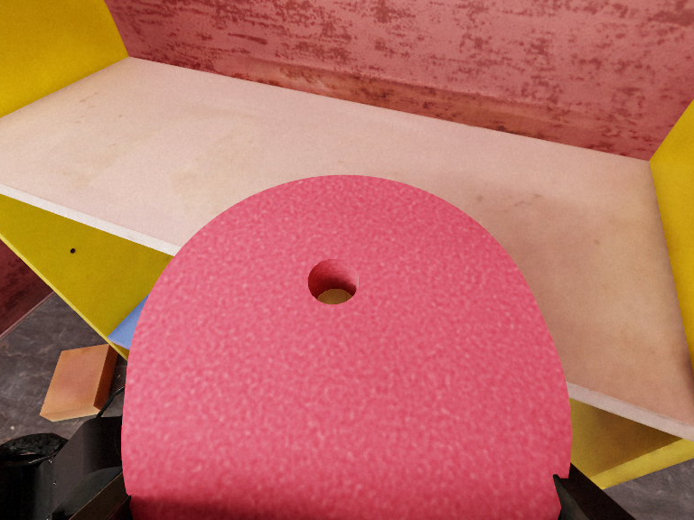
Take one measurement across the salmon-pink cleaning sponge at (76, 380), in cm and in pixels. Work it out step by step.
Physical size ≈ 8.3 cm
Endpoints: (54, 373), (109, 392)
Apparent size = sqrt((109 - 54)^2 + (392 - 373)^2) = 58 px
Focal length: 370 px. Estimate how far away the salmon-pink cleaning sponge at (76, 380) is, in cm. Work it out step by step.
Distance = focal length * physical size / apparent size = 370 * 8.3 / 58 = 52.9 cm
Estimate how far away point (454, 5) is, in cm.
38.4
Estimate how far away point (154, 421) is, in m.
0.076
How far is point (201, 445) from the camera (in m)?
0.074
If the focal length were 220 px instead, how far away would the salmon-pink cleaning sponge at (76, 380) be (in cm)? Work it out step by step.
Distance = focal length * physical size / apparent size = 220 * 8.3 / 58 = 31.5 cm
